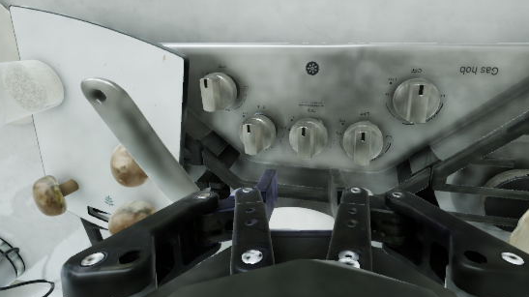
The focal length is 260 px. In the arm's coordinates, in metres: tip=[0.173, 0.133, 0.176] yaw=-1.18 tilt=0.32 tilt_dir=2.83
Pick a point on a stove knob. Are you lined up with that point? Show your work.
Stove knob: at (305, 136)
Spot straight below the gripper: (328, 108)
Offset right in the picture ≈ -0.020 m
Offset up in the picture ≈ -0.019 m
Picture right, in the arm's axes = (cos(yaw), sin(yaw)) = (cos(-1.18), sin(-1.18)) = (0.381, -0.925)
Picture up, in the arm's axes = (-sin(yaw), cos(yaw)) = (0.925, 0.381)
Move = offset right · picture right + offset up · picture up = -0.020 · (0.381, -0.925) + (-0.019) · (0.925, 0.381) = (-0.025, 0.011) m
Goal = tip + move = (0.173, 0.133) + (-0.025, 0.011) = (0.148, 0.144) m
Length of the move = √((-0.025)² + 0.011²) = 0.027 m
Lined up (within 0.02 m)? 0.027 ≥ 0.02, so no
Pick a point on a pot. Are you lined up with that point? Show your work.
Pot: at (170, 171)
Spot straight below the gripper: (328, 108)
Offset right in the picture ≈ -0.093 m
Offset up in the picture ≈ -0.001 m
Picture right, in the arm's axes = (cos(yaw), sin(yaw)) = (cos(-1.18), sin(-1.18)) = (0.381, -0.925)
Picture up, in the arm's axes = (-sin(yaw), cos(yaw)) = (0.925, 0.381)
Move = offset right · picture right + offset up · picture up = -0.093 · (0.381, -0.925) + (-0.001) · (0.925, 0.381) = (-0.036, 0.086) m
Goal = tip + move = (0.173, 0.133) + (-0.036, 0.086) = (0.137, 0.219) m
Length of the move = √((-0.036)² + 0.086²) = 0.093 m
Lined up (within 0.02 m)? 0.093 ≥ 0.02, so no
